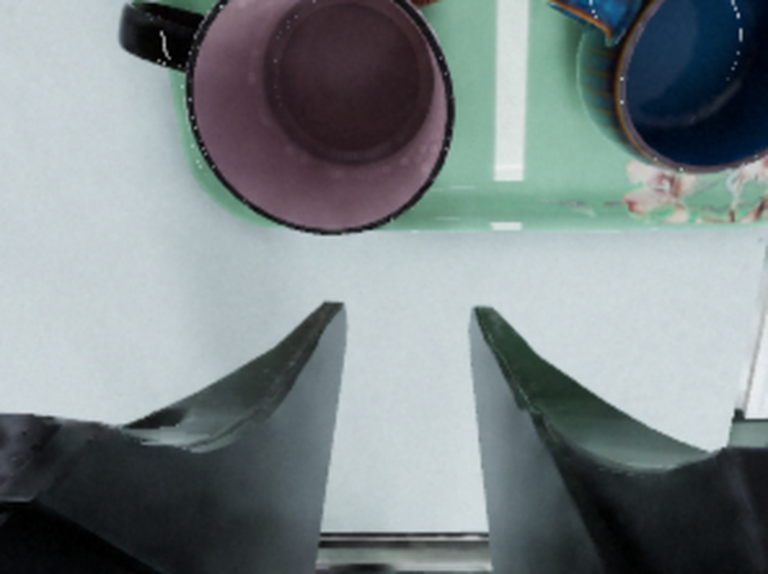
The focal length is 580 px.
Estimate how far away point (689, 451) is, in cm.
6.6
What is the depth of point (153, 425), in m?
0.077
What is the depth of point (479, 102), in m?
0.274
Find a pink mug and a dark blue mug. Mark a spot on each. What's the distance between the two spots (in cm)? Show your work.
Pink mug: at (296, 143), depth ≈ 27.4 cm
Dark blue mug: at (766, 19), depth ≈ 24.0 cm
Difference in the image plane ≈ 20.7 cm
Depth difference = 27.4 - 24.0 = 3.4 cm
Total distance = sqrt(difference in the image plane^2 + depth difference^2) = sqrt(20.7^2 + 3.4^2) = 21.0 cm
